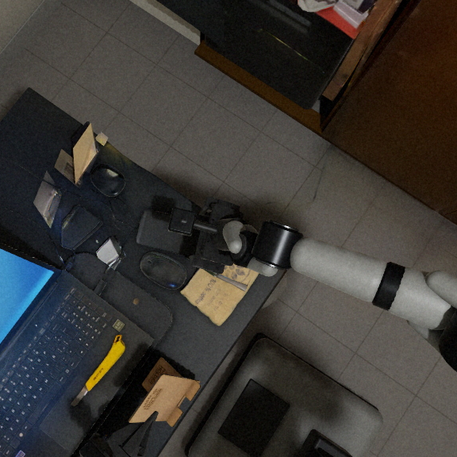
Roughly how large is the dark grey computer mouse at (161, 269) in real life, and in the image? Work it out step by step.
True span ≈ 10.1 cm
Opposite edges: (141, 259), (184, 281)
Span in pixels = sqrt((184 - 141)^2 + (281 - 259)^2) = 48 px
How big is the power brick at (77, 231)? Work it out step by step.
True span ≈ 9.0 cm
Opposite edges: (65, 248), (91, 213)
Span in pixels = sqrt((91 - 65)^2 + (248 - 213)^2) = 44 px
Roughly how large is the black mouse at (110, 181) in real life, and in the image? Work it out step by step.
True span ≈ 7.6 cm
Opposite edges: (93, 168), (121, 190)
Span in pixels = sqrt((121 - 93)^2 + (190 - 168)^2) = 36 px
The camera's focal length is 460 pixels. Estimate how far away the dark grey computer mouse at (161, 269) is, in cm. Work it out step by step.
Distance from the camera = focal length * true span / span in pixels = 460 * 10.1 / 48 = 96.8 cm
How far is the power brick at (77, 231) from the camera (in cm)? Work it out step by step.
Distance from the camera = focal length * true span / span in pixels = 460 * 9.0 / 44 = 94.1 cm
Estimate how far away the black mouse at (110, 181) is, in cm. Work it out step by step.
Distance from the camera = focal length * true span / span in pixels = 460 * 7.6 / 36 = 97.1 cm
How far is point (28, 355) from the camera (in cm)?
91.0
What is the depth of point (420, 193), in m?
1.682
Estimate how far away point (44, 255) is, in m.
0.973
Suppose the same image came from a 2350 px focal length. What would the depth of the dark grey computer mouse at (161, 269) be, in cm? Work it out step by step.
Distance from the camera = focal length * true span / span in pixels = 2350 * 10.1 / 48 = 494.5 cm
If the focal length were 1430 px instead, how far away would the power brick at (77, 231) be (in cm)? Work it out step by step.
Distance from the camera = focal length * true span / span in pixels = 1430 * 9.0 / 44 = 292.5 cm
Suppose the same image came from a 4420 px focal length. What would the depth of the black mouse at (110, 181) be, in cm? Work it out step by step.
Distance from the camera = focal length * true span / span in pixels = 4420 * 7.6 / 36 = 933.1 cm
